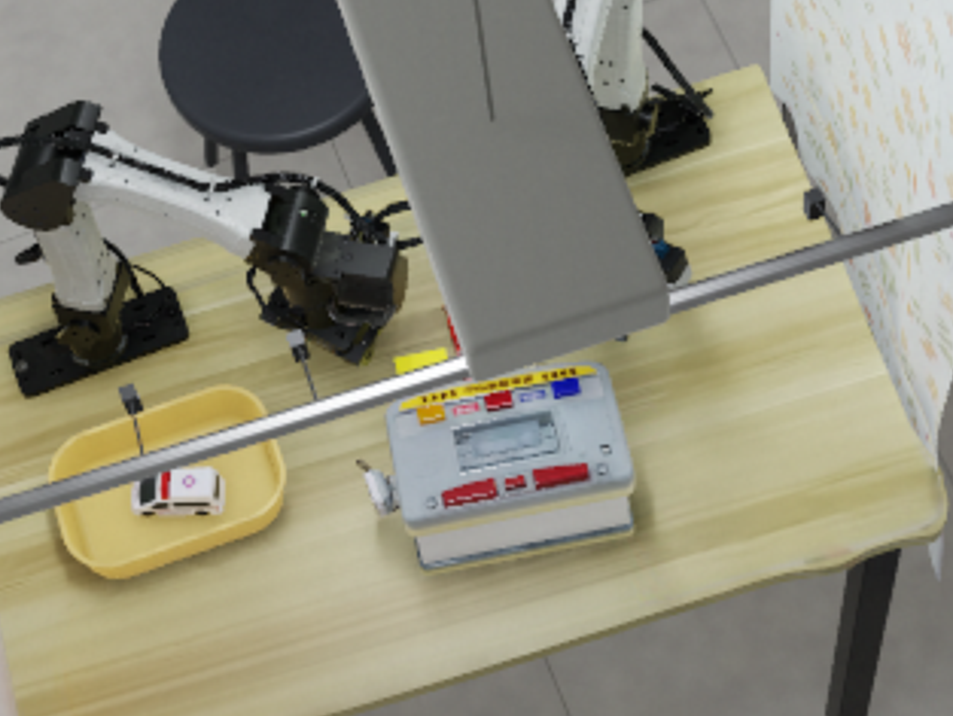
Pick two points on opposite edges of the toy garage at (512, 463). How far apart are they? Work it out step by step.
Real span ≈ 23.3 cm
Edge pixels: (396, 487), (626, 441)
Span in pixels = √((626 − 396)² + (487 − 441)²) = 235 px
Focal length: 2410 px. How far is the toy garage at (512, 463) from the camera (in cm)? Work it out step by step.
Depth = focal length × real span / span in pixels = 2410 × 23.3 / 235 = 238.9 cm
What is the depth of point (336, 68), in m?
3.139
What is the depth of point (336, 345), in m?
2.451
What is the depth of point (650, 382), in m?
2.572
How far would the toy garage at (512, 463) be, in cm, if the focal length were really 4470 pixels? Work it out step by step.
Depth = focal length × real span / span in pixels = 4470 × 23.3 / 235 = 443.2 cm
